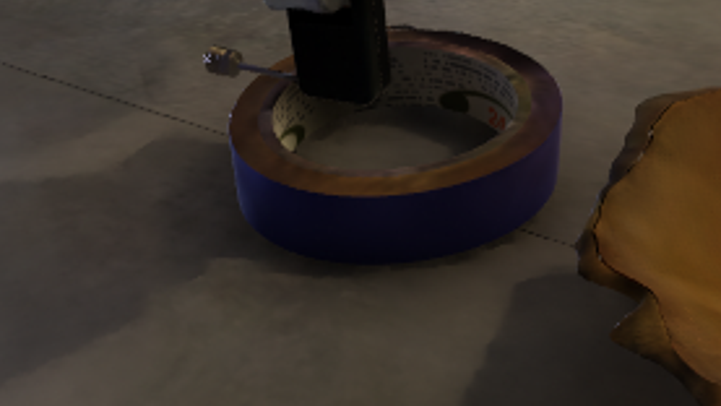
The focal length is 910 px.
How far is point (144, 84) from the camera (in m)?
0.351
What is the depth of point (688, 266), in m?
0.169
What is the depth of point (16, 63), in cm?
37.8
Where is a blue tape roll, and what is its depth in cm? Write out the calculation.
Location: (365, 201)
Endpoints: (232, 147), (559, 147)
Size in pixels = 559 - 232 = 327 px
Physical size ≈ 8.9 cm
Distance from the camera = focal length * physical size / size in pixels = 910 * 8.9 / 327 = 24.8 cm
